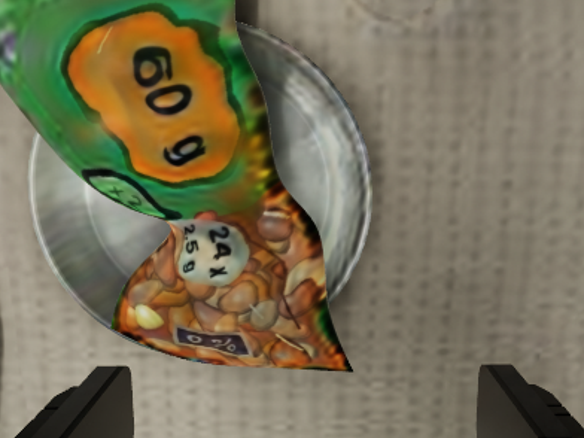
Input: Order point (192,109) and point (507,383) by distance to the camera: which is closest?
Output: point (507,383)
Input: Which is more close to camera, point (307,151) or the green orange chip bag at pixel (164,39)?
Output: the green orange chip bag at pixel (164,39)
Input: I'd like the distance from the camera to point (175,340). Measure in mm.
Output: 236 mm
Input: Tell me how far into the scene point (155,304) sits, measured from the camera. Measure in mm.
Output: 230 mm
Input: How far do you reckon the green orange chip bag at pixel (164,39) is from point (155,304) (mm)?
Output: 100 mm
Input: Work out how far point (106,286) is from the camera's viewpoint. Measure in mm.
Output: 261 mm
